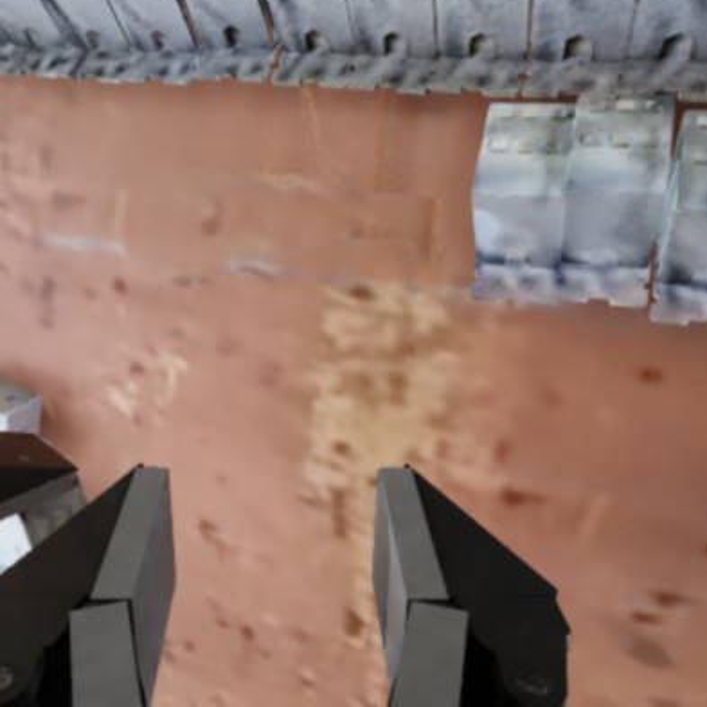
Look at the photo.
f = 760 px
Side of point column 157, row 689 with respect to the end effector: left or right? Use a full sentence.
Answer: From the hand's current position, point column 157, row 689 is to the left.
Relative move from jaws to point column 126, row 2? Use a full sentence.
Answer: The move that takes the tool tip to point column 126, row 2, in its own frame, is 4.4 centimeters to the left, 9.8 centimeters up and 11.5 centimeters forward.
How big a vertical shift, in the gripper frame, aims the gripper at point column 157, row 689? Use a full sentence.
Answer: In the end effector frame, the vertical misalignment between the approach axis and point column 157, row 689 is 19.6 centimeters down.
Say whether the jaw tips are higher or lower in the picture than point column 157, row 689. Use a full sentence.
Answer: In the picture, the jaw tips appear higher than point column 157, row 689.
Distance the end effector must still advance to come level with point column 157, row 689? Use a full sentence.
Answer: Projected onto the approach axis, the distance from the fingertips to point column 157, row 689 comes to 14.5 centimeters.
